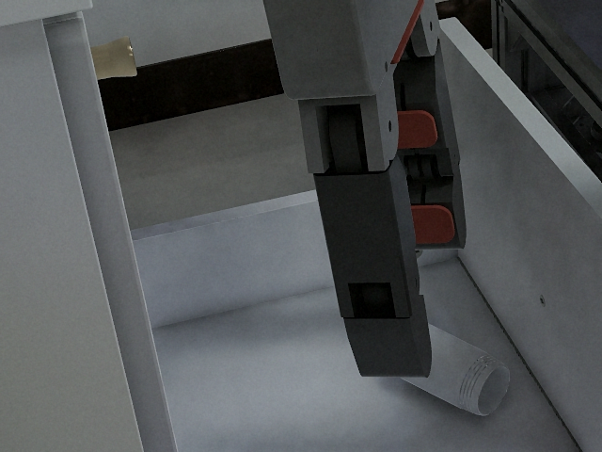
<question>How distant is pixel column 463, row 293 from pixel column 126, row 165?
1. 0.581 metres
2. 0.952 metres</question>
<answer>2</answer>
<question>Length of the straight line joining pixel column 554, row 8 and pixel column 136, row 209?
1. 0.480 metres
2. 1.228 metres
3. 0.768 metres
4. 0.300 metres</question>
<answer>3</answer>
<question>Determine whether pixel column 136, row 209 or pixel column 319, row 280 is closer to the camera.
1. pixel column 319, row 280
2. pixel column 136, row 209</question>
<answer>1</answer>
